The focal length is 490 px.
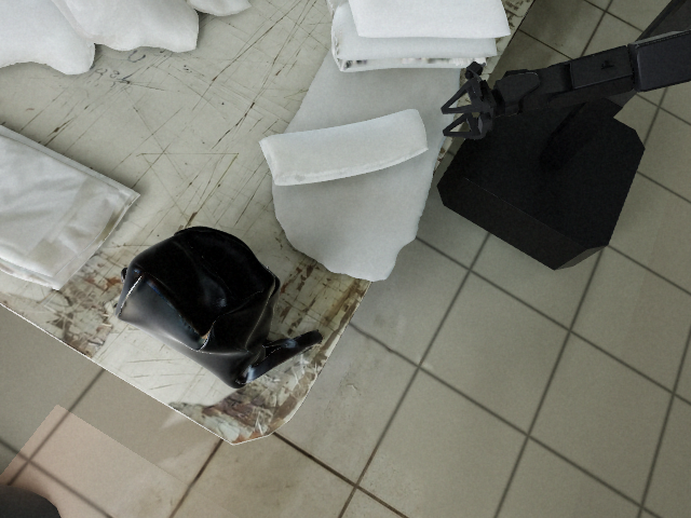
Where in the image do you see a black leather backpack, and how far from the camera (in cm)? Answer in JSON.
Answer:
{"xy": [206, 281], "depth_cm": 66.5}

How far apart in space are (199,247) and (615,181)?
162.3cm

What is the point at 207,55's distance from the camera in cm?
109.8

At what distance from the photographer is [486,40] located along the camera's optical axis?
3.493 ft

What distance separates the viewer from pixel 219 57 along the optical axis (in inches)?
43.35

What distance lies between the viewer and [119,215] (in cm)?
90.5

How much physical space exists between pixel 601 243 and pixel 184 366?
144.3cm

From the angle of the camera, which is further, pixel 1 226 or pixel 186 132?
pixel 186 132

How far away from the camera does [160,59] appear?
107.5cm

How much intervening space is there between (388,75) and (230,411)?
81.3cm

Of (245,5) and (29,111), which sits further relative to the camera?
(245,5)

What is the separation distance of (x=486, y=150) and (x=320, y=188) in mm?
958

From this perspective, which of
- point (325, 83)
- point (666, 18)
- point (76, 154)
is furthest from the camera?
point (666, 18)

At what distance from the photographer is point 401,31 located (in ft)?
3.196

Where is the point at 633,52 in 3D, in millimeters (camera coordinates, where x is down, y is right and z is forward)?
(-382, 532, 902)

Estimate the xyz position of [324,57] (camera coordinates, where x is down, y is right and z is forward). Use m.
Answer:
(-0.473, -0.049, 1.146)

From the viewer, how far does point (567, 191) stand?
1731 mm

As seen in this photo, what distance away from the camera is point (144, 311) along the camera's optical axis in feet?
2.160
